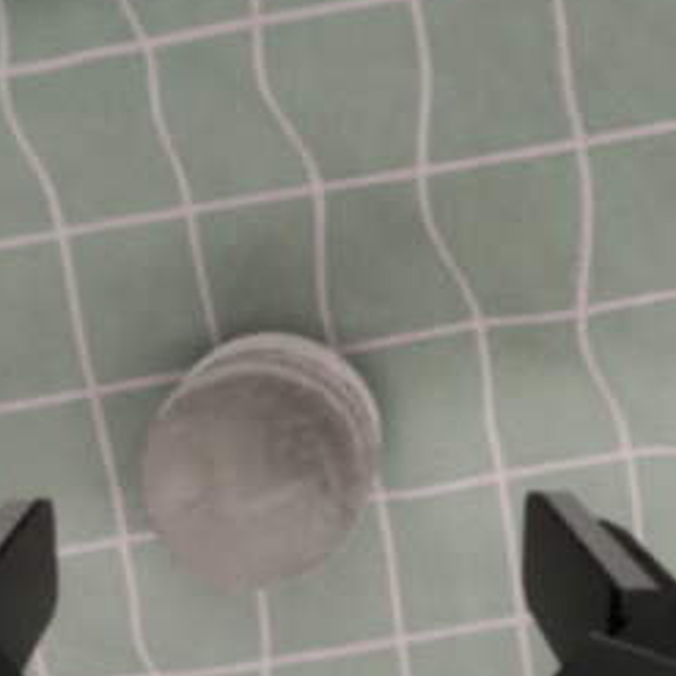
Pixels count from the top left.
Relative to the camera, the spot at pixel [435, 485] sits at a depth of 9.9 inches.
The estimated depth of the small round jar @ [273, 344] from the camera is 8.7 inches.
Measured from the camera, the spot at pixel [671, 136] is 9.3 inches away.
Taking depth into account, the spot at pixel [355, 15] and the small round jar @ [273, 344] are 3.8 inches apart.
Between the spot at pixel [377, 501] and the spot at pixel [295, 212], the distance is 3.7 inches.
